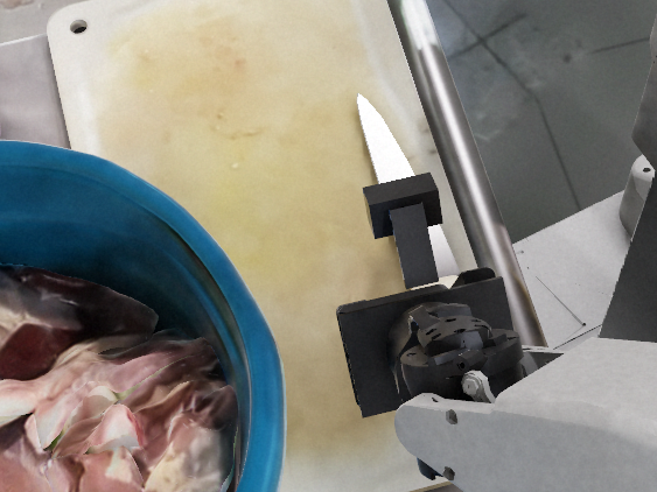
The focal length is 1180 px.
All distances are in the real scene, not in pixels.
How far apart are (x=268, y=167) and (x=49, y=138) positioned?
7.52 inches

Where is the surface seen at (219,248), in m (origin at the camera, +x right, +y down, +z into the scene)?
(-0.070, 0.002, 0.763)

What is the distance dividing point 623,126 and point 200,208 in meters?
1.194

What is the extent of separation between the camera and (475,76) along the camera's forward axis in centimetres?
201.8

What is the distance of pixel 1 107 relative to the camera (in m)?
1.002

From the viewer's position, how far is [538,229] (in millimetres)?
1880

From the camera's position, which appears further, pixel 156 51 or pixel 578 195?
pixel 578 195

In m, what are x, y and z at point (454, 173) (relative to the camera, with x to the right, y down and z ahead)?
(0.100, -0.058, 0.937)

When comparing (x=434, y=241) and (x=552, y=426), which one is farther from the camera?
(x=434, y=241)

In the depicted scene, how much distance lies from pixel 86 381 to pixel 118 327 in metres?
0.060

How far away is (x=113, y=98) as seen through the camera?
98.0 centimetres

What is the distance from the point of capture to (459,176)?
0.933 m

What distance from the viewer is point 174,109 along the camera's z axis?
3.187ft

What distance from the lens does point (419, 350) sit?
0.608 metres

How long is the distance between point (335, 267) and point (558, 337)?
2.300 feet

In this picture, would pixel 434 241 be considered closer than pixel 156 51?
Yes

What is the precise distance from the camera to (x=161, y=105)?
3.195ft
